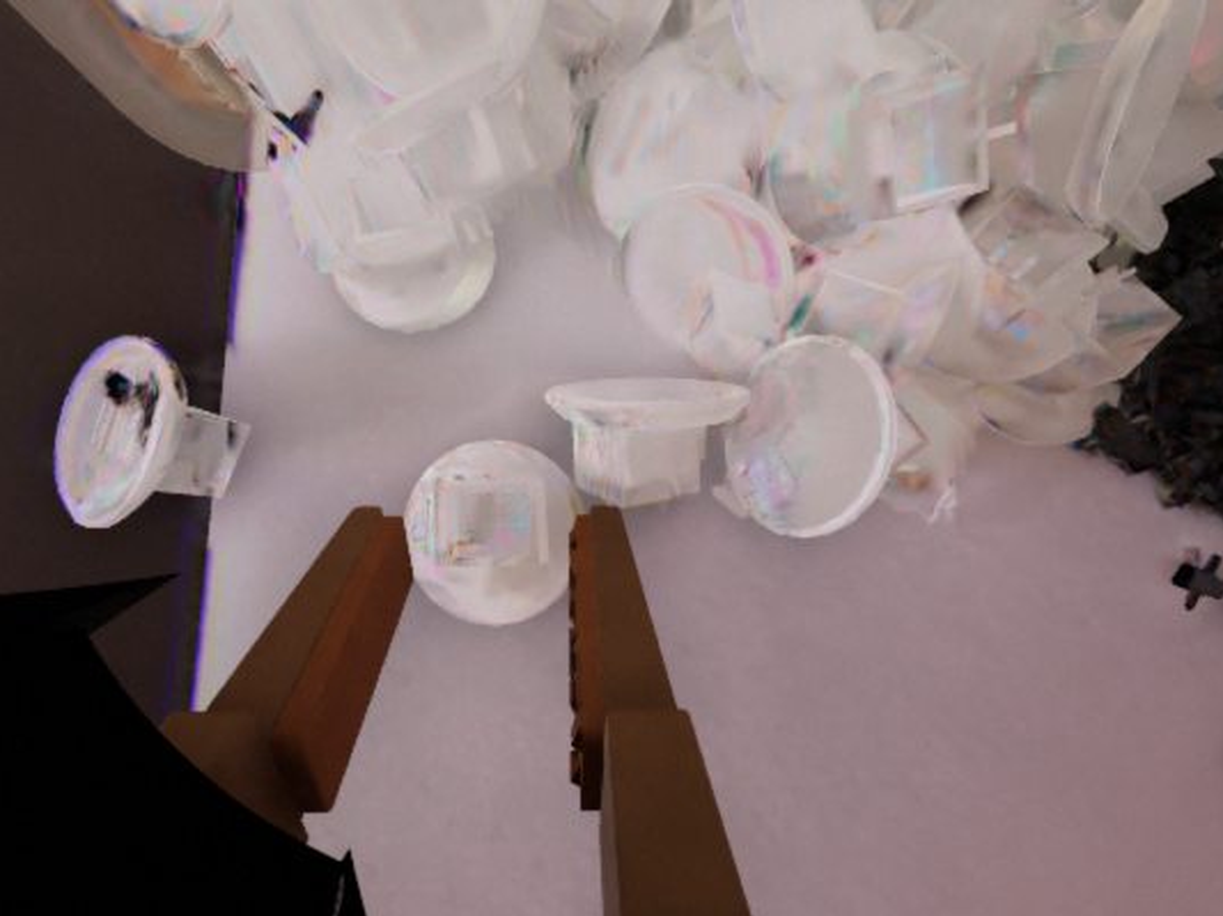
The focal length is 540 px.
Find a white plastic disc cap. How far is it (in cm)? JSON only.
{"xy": [448, 285], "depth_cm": 10.6}
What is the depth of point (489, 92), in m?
0.080
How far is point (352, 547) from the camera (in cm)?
7.1
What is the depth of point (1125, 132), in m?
0.089
